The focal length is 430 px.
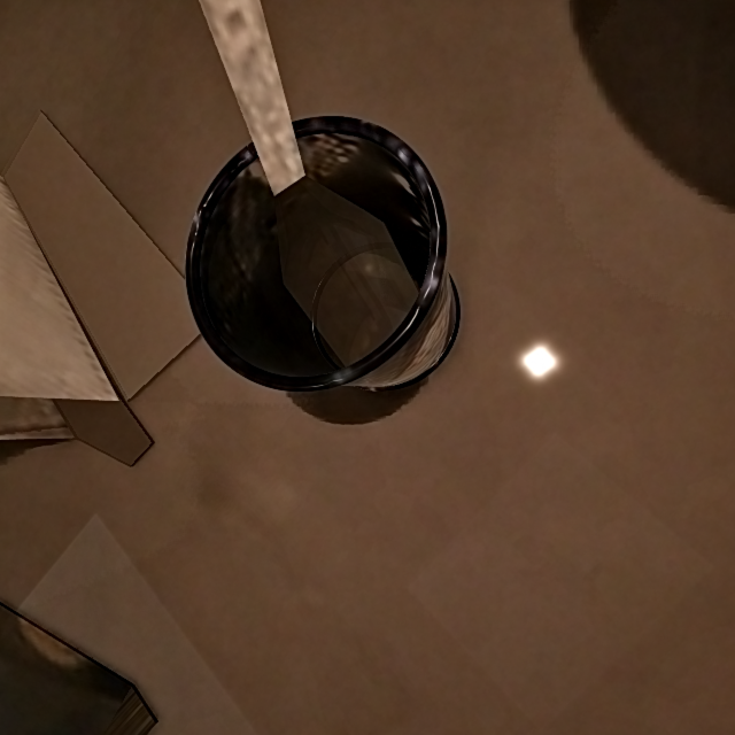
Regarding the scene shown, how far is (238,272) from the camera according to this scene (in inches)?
7.26

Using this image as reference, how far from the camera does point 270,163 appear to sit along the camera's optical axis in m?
0.153

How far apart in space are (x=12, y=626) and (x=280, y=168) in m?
0.341

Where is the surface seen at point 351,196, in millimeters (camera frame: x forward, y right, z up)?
(194, -7, 76)

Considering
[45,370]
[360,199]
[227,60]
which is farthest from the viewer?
[45,370]

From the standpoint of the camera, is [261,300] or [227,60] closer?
[227,60]

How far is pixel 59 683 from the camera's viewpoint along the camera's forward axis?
0.270 metres

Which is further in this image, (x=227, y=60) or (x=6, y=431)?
(x=6, y=431)

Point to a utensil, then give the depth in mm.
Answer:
(351, 301), 210 mm

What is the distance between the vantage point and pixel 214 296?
0.552ft

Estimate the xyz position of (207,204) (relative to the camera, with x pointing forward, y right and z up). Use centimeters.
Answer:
(15.8, -5.8, 5.9)

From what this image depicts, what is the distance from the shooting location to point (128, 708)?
0.833 ft

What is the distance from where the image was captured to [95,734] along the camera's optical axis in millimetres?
258

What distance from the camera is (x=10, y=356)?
0.232 m

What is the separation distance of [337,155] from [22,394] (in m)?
0.199

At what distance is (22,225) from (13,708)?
0.324 meters

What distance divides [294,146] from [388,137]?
0.034 m

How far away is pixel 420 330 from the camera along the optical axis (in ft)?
0.497
